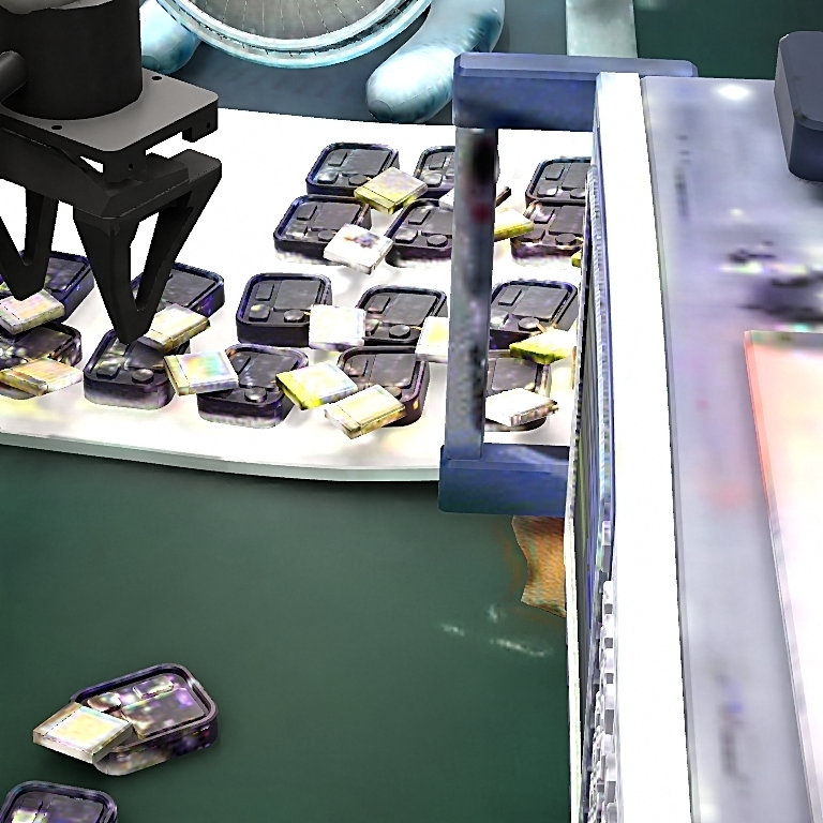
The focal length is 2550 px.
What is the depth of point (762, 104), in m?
0.774
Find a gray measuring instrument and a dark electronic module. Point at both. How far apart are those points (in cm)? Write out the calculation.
Gray measuring instrument: at (706, 601), depth ≈ 56.2 cm
Dark electronic module: at (114, 711), depth ≈ 94.6 cm
Offset across the image ≈ 18.8 cm
Depth offset = 94.6 − 56.2 = 38.4 cm
Total distance = √(offset across the image² + depth offset²) = √(18.8² + 38.4²) = 42.8 cm
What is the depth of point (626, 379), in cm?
63.9
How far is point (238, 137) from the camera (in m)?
1.347
